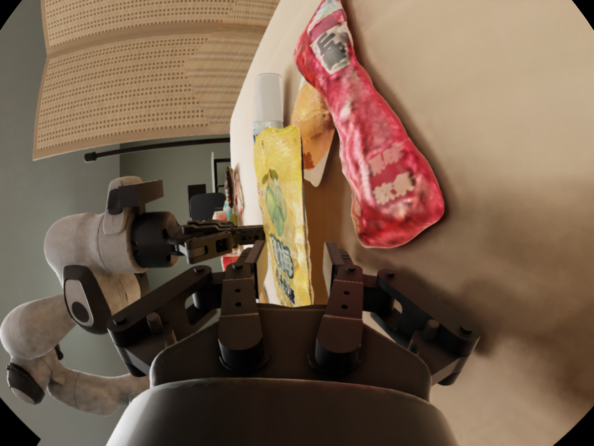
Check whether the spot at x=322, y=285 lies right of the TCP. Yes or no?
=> Yes.
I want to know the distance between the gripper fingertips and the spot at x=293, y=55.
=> About 16.4 cm.
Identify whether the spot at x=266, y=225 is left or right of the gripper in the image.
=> Left.
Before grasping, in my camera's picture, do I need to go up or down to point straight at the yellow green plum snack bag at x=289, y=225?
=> Up.
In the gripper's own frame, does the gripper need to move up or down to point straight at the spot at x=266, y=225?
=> Down.
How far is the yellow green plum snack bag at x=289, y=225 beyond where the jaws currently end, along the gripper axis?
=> About 3.0 cm.
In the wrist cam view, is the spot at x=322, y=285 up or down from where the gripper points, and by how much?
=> Down 5.0 cm.
